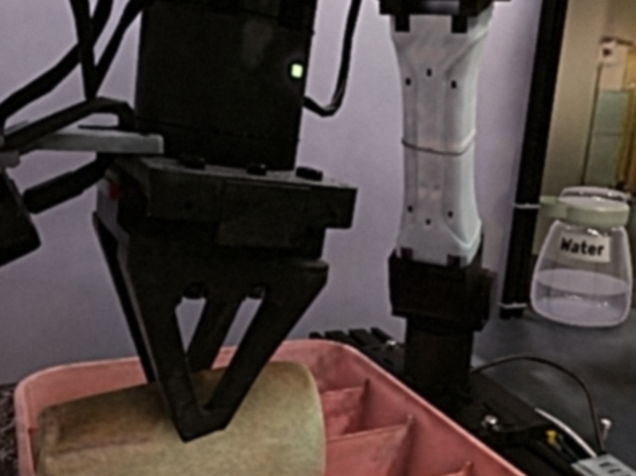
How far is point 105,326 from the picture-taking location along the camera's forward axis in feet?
2.265

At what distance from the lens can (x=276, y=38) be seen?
0.207m

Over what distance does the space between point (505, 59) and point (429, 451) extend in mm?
542

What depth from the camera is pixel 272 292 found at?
217 millimetres

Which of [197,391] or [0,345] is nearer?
[197,391]

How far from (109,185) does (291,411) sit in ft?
0.356

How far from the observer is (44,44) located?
0.616 metres

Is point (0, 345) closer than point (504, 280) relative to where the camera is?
Yes

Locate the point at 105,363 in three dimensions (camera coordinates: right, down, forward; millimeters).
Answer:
(-144, 86, 451)

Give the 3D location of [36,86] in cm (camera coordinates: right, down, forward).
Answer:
(-9.4, -5.1, 22.6)

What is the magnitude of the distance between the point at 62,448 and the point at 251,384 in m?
0.065

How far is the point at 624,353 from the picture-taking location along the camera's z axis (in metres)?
0.754

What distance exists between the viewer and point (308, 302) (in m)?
0.226

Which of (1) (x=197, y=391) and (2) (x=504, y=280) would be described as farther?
(2) (x=504, y=280)

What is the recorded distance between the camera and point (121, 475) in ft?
0.738

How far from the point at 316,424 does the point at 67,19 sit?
1.654 feet

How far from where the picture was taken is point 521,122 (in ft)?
2.691
